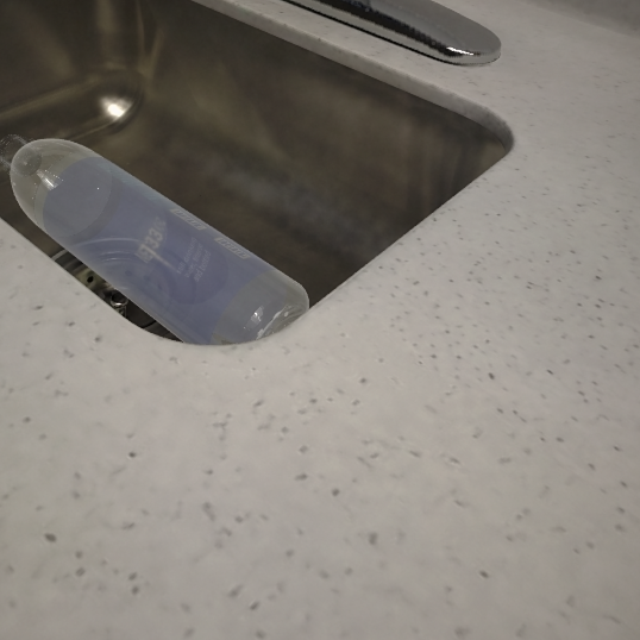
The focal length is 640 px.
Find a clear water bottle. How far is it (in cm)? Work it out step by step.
Pixel: (67, 190)
Edges: (114, 286), (170, 200)
Span in the image = sqrt((170 - 114)**2 + (286 - 200)**2) = 103 px
Physical span ~ 6.8 cm
Depth = focal length * physical span / span in the image = 640 * 6.8 / 103 = 42.3 cm
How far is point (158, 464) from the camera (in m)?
0.19
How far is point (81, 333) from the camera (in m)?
0.22
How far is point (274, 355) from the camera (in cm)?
22.2
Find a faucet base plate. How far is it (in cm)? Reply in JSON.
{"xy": [430, 19], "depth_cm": 43.0}
